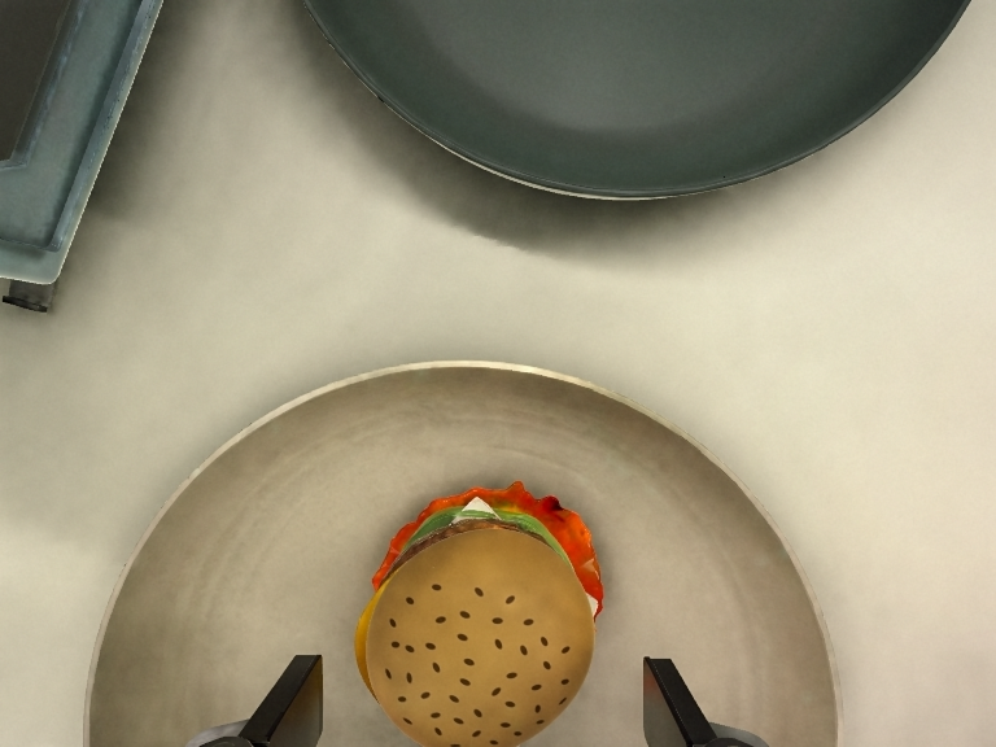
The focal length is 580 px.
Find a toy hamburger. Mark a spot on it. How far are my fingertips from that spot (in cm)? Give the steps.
Where the fingertips would meet: pixel (484, 666), depth ≈ 17.0 cm
Toy hamburger: pixel (485, 573), depth ≈ 16.2 cm
Forward = object depth - fingertip depth = 16.2 - 17.0 = -0.8 cm
Right of the fingertips ≈ 0.0 cm
Down from the fingertips ≈ -3.0 cm
Distance = √(forward² + right² + down²) = √((-0.8)² + 0.0² + (-3.0)²) = 3.1 cm
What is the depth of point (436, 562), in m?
0.167
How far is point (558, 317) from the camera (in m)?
0.226
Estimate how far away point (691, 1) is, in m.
0.220
